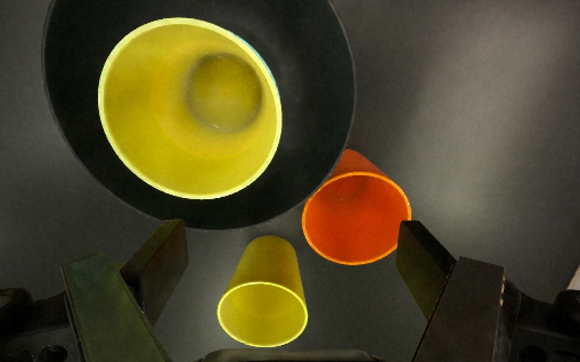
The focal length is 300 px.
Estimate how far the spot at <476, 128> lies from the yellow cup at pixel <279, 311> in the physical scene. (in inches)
9.9

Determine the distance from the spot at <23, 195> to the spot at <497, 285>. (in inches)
15.9

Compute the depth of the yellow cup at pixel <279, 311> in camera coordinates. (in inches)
11.7

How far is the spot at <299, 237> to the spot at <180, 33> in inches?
9.3

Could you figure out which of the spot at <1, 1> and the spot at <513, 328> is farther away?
spot at <1, 1>

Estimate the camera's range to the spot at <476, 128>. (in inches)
10.6

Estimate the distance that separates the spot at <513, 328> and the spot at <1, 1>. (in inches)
14.5

